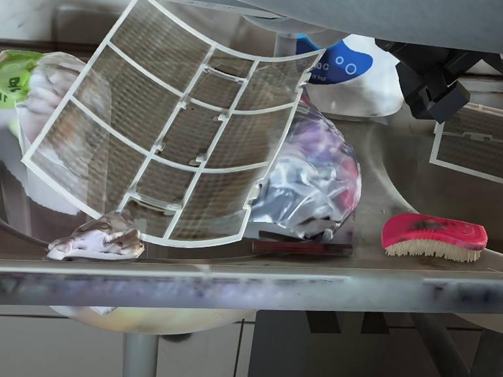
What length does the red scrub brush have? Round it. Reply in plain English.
Measured along its longest side, the red scrub brush is about 11 centimetres.
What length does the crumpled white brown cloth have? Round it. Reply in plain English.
Measured along its longest side, the crumpled white brown cloth is about 8 centimetres.
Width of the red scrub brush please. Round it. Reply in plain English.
The width of the red scrub brush is 4 centimetres.
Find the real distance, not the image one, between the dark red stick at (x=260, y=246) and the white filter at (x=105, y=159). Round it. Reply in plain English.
As the crow flies, the dark red stick at (x=260, y=246) to the white filter at (x=105, y=159) is 18 centimetres.
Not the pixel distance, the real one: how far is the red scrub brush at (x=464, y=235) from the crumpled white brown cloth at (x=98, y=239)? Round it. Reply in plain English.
The distance separating the red scrub brush at (x=464, y=235) and the crumpled white brown cloth at (x=98, y=239) is roughly 37 centimetres.
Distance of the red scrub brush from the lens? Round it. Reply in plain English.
From the viewpoint of this photo, the red scrub brush is 98 centimetres away.
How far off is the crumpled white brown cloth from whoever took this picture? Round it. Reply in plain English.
The range from the camera to the crumpled white brown cloth is 92 centimetres.
